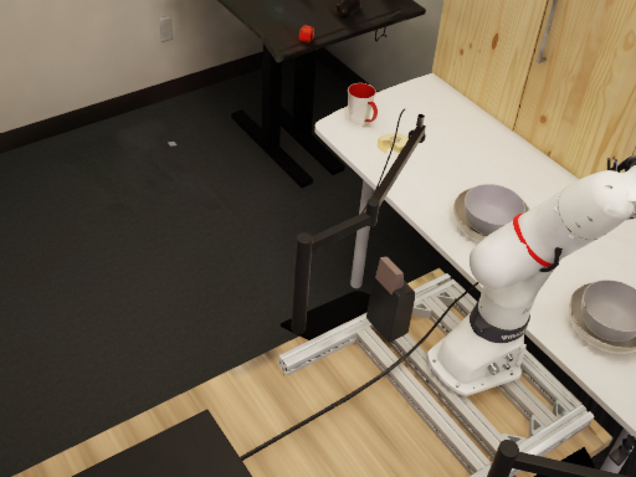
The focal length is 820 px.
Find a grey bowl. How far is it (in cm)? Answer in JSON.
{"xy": [603, 317], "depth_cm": 209.7}
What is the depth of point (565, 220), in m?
1.464
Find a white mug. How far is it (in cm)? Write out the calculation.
Pixel: (362, 104)
Endpoints: (362, 83), (362, 123)
Size in the image = 123 - 83 = 40 px
Real size: about 12.8 cm
Distance from the camera = focal length * real size / size in the image = 820 * 12.8 / 40 = 262.4 cm
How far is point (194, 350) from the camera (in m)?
2.855
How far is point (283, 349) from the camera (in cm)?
192.8
